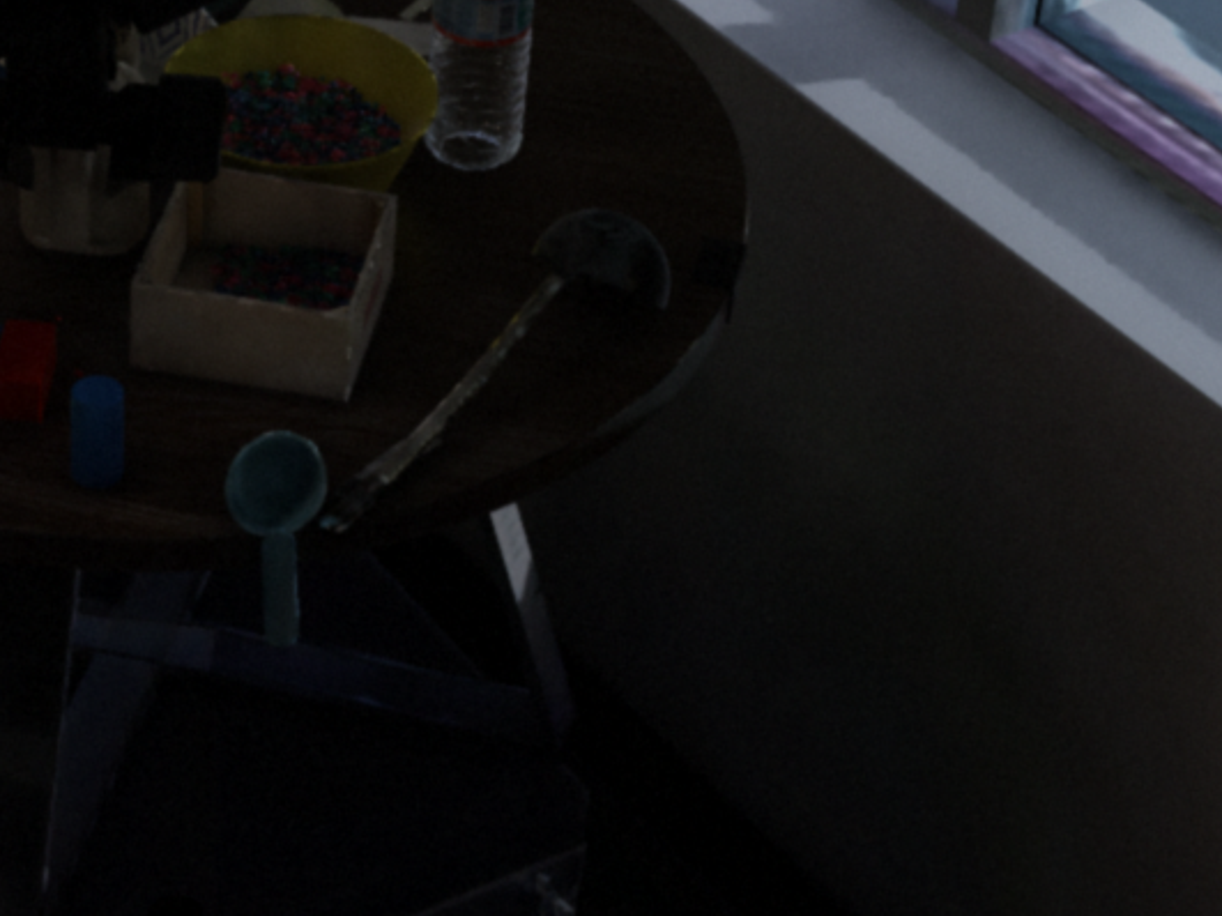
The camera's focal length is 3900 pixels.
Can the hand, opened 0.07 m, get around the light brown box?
Nope

